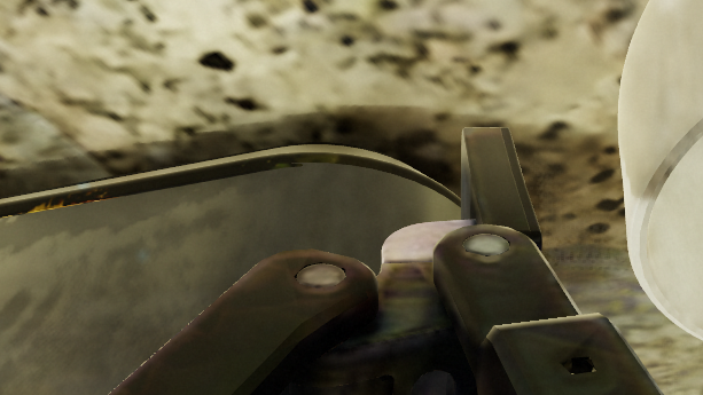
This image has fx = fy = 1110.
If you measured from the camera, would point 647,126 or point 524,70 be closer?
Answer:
Point 647,126
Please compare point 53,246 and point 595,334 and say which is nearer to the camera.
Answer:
Point 595,334
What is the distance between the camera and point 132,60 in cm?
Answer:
23.5 cm
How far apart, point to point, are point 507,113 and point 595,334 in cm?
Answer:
15.2 cm
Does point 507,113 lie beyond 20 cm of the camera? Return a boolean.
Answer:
True
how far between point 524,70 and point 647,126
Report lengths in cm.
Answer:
6.8 cm
